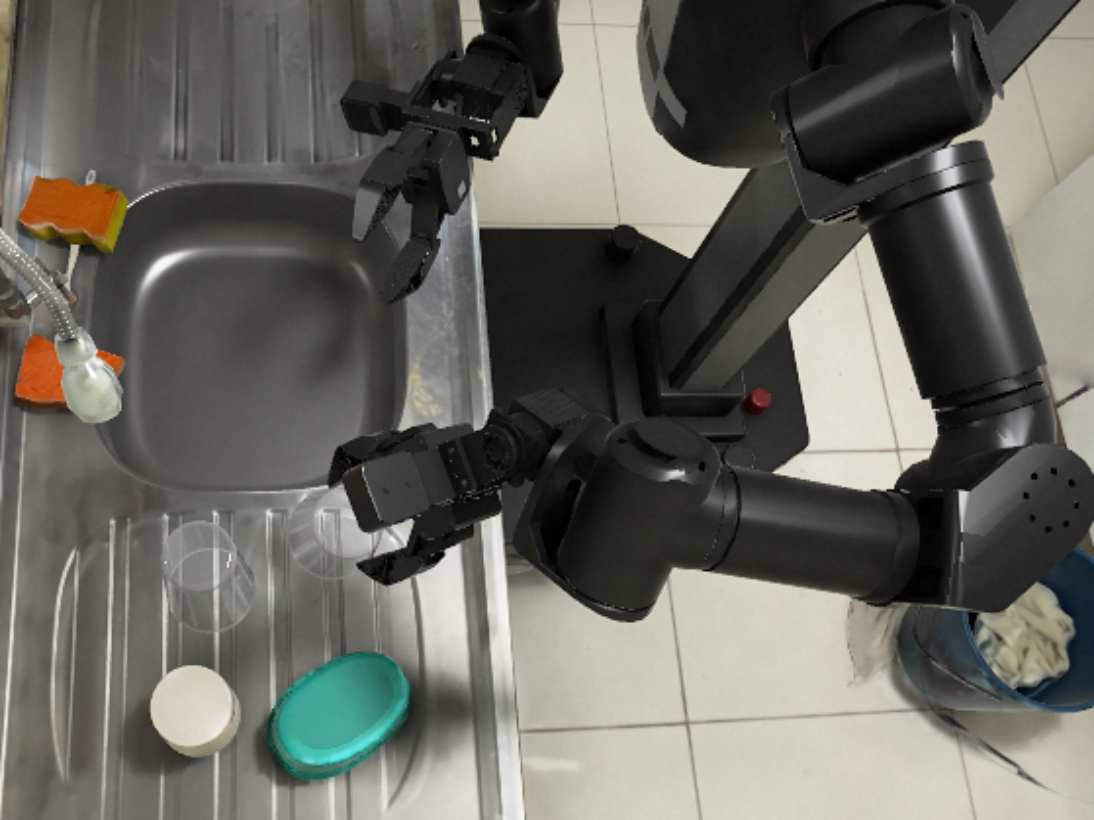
**Question:** how far between the tap at pixel <94, 402> and the teal plastic tub at pixel <325, 727>
**Answer:** 39.1 cm

**Question:** Can you tell me which is farther away, the tap at pixel <94, 402> or the teal plastic tub at pixel <325, 727>?
**Answer:** The teal plastic tub

**Question:** How wide does the painted cup at pixel <177, 715> measure?
**Answer:** 7.1 cm

**Question:** What is the maximum extent of the teal plastic tub at pixel <325, 727>?
**Answer:** 14.7 cm

**Question:** I'm about to grab the teal plastic tub at pixel <325, 727>. How wide is it?
**Answer:** 10.0 cm

**Question:** At what distance from the camera does the painted cup at pixel <177, 715> appear?
**Answer:** 94.6 cm

